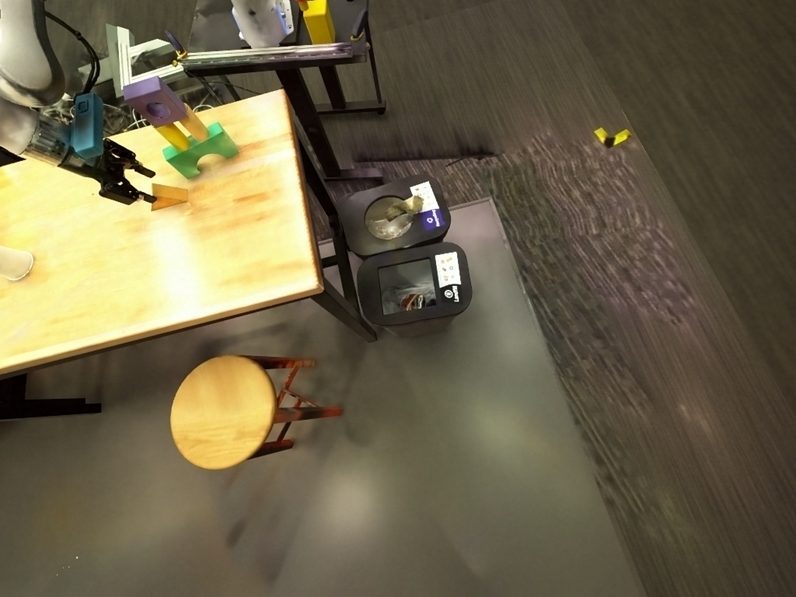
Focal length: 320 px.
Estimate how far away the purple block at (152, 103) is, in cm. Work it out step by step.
True size ≈ 8.1 cm
Opposite edges: (141, 115), (169, 87)
Size in pixels = √((169 - 141)² + (115 - 87)²) = 40 px
Distance from the camera = focal length × true size / size in pixels = 320 × 8.1 / 40 = 64.8 cm
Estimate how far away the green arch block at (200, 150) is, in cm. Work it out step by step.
True size ≈ 15.5 cm
Opposite edges: (171, 166), (229, 136)
Size in pixels = √((229 - 171)² + (166 - 136)²) = 65 px
Distance from the camera = focal length × true size / size in pixels = 320 × 15.5 / 65 = 76.3 cm
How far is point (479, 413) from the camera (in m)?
1.51
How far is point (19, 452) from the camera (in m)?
1.66
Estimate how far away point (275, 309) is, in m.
1.74
